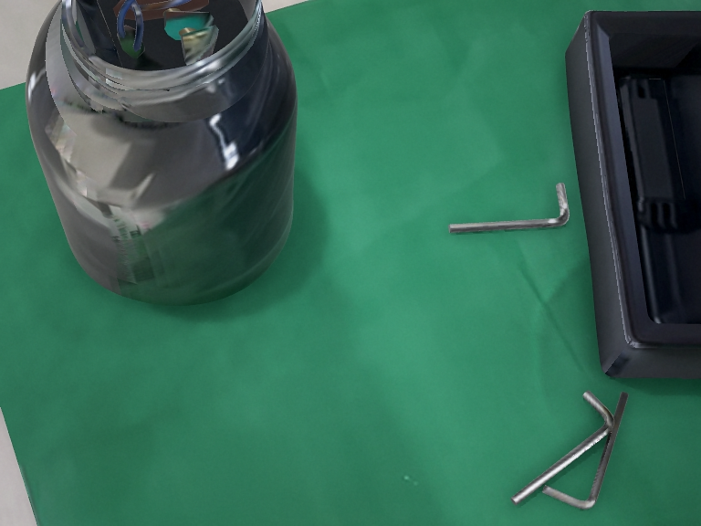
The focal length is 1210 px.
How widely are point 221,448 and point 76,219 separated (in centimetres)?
11.6

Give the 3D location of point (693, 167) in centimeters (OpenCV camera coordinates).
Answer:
(17.0, -4.7, 60.0)

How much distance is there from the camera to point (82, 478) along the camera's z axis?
0.513m

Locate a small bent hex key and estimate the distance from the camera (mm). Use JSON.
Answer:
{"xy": [608, 443], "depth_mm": 533}

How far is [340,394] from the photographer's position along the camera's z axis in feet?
1.765

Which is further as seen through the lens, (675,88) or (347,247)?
(675,88)

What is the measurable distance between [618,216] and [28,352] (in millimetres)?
271

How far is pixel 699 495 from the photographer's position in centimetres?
52.9

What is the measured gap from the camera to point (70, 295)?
0.550 meters

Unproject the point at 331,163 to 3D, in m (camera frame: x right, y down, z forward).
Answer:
(-0.009, -0.048, 0.590)

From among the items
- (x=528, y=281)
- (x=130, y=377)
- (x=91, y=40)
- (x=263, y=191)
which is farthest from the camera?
(x=528, y=281)

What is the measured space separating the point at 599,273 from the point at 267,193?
16.3 cm

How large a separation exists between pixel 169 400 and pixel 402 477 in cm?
10.7

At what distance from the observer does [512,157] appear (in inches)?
23.60

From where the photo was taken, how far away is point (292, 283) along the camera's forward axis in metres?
0.560

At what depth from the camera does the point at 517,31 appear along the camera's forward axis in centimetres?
63.4

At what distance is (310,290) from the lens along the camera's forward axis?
1.835 feet

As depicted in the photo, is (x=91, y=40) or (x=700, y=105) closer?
(x=91, y=40)
